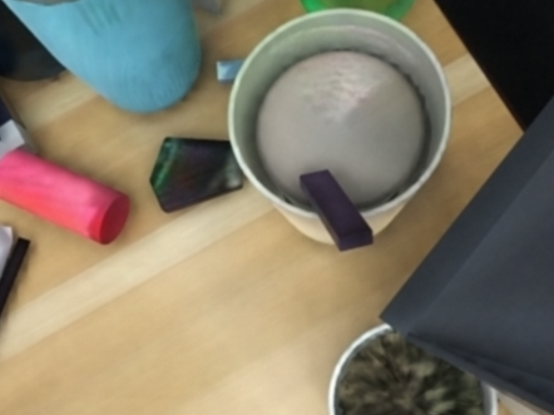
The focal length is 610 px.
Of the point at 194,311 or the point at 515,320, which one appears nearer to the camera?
the point at 515,320

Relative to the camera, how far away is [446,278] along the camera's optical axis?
0.716 ft

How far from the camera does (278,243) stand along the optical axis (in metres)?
0.387

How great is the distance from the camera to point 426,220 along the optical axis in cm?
38.2

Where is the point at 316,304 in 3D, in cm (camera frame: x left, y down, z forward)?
(-2.5, 6.0, 37.5)

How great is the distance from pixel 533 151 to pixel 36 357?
1.037 feet

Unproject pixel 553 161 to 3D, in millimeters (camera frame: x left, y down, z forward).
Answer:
(-101, -17, 226)

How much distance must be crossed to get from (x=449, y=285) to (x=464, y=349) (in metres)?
0.023

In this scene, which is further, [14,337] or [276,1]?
[276,1]

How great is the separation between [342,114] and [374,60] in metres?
0.031

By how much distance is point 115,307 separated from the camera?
1.268 feet

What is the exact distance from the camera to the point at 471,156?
38.9cm

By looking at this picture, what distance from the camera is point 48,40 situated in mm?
314

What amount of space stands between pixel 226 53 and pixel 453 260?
10.16 inches

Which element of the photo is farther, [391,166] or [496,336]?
[391,166]

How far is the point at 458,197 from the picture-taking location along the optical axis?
0.383 metres

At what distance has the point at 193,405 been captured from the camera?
14.43 inches
